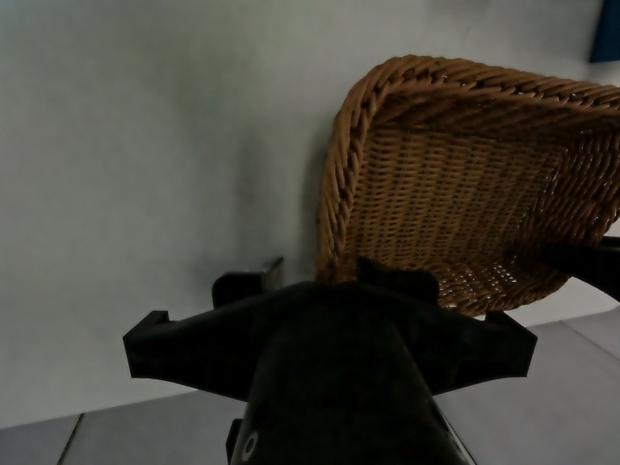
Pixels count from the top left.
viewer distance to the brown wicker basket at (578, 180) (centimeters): 23.0
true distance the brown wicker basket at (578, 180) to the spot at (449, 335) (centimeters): 26.6
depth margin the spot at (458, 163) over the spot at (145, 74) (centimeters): 7.6
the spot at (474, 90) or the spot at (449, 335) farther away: spot at (474, 90)
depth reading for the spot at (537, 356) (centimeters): 39.8
